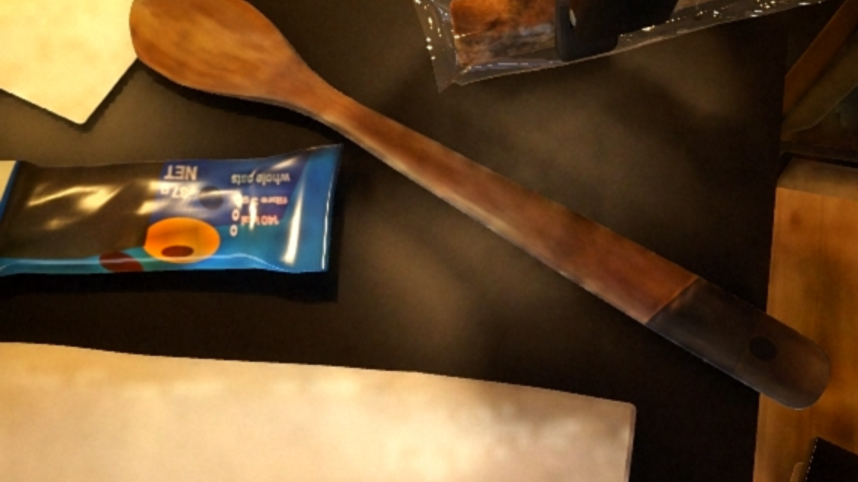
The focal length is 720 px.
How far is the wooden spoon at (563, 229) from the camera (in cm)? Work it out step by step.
Real size ≈ 30.1 cm
Edge pixels: (133, 1), (830, 371)
Apparent size = √((830 − 133)² + (371 − 1)²) = 789 px
Depth = focal length × real size ÷ apparent size = 720 × 30.1 ÷ 789 = 27.5 cm
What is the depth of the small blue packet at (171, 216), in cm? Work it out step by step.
Real size ≈ 4.1 cm
Edge pixels: (171, 161), (172, 270)
Apparent size = √((172 − 171)² + (270 − 161)²) = 109 px
Depth = focal length × real size ÷ apparent size = 720 × 4.1 ÷ 109 = 27.1 cm
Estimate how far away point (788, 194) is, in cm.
104.8
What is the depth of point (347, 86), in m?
0.290
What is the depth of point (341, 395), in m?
0.220
